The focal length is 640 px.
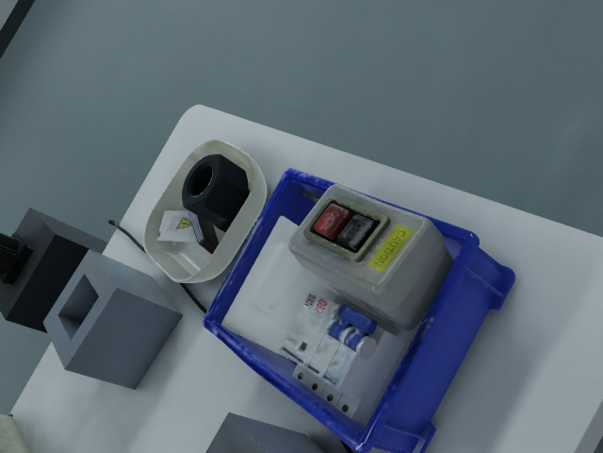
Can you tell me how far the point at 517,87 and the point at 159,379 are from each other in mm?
1121

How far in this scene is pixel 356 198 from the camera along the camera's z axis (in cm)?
41.9

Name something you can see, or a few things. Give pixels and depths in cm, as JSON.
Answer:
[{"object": "large black nut", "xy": [223, 189], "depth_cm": 58.5}, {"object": "grey block", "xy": [86, 324], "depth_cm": 59.7}, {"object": "grey switch box", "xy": [366, 266], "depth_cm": 37.9}]

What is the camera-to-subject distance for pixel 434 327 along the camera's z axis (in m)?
0.38

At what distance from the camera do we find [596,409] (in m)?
0.35

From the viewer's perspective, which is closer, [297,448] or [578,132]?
[297,448]

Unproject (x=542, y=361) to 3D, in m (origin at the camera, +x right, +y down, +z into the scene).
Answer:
(0.144, 0.081, 0.385)

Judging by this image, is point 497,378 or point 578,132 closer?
point 497,378

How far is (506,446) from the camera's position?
379 mm

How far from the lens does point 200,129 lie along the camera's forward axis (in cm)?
76.7

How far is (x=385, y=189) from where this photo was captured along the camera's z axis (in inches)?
20.75

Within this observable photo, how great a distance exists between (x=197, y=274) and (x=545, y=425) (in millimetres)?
331

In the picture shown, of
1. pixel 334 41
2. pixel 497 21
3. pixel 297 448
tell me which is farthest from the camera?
pixel 334 41

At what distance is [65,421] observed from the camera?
0.70 metres

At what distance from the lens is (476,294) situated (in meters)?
0.41

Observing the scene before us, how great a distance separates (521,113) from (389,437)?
1157mm

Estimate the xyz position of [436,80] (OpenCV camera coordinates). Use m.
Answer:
(0.339, -0.365, 1.612)

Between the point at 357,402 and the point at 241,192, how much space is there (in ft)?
0.85
